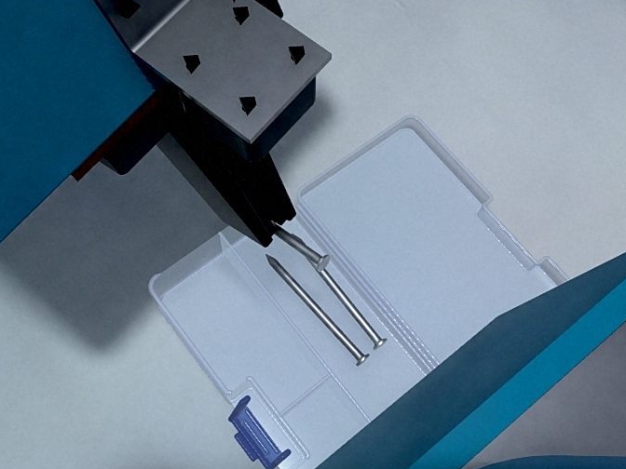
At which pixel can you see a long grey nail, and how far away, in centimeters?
(302, 247), 23.5 centimeters

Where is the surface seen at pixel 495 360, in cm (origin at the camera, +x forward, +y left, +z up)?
(11.7, -3.0, -2.1)

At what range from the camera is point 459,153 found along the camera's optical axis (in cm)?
31.0

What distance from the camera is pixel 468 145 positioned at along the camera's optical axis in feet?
1.023

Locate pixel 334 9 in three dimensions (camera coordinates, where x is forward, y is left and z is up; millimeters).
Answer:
(333, -10, 107)

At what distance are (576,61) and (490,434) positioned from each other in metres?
0.284

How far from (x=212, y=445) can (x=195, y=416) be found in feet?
0.042

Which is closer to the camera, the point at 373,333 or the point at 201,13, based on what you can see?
the point at 201,13

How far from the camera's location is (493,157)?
31.1 cm

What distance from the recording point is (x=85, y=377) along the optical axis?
0.862 feet

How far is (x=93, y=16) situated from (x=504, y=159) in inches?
8.38

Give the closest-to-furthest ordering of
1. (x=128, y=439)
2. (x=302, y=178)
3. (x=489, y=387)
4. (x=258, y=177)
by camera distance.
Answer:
1. (x=489, y=387)
2. (x=258, y=177)
3. (x=128, y=439)
4. (x=302, y=178)

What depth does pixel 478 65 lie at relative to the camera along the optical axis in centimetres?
32.7

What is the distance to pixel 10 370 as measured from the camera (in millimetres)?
261

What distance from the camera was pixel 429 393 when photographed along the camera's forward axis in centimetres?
13.9

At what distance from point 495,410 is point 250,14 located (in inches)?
4.03

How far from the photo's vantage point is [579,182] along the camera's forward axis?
1.015ft

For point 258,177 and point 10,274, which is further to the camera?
point 10,274
